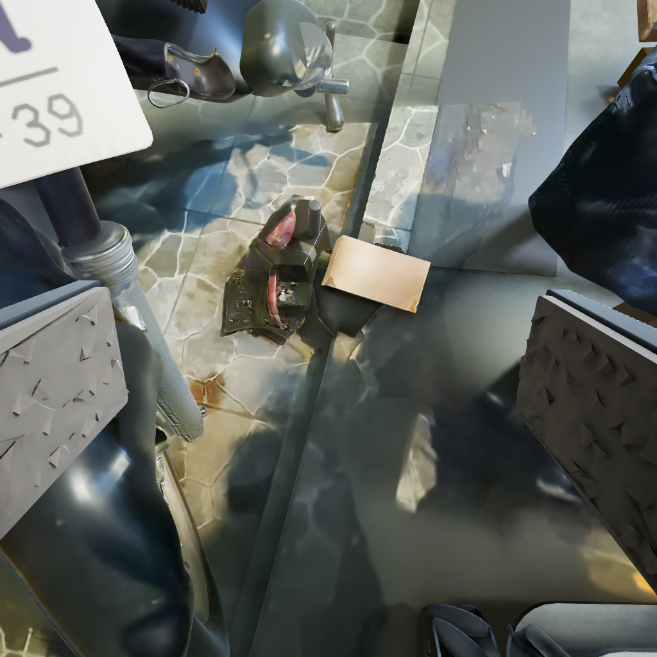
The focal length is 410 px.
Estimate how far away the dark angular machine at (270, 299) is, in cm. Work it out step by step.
True size ≈ 27.5 cm
Edge pixels: (223, 330), (329, 262)
Apparent size = sqrt((329 - 223)^2 + (330 - 262)^2) = 126 px
Depth = focal length * true size / apparent size = 410 * 27.5 / 126 = 89.5 cm
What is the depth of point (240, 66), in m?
0.65
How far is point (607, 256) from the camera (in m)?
0.38
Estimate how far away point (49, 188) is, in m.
0.29
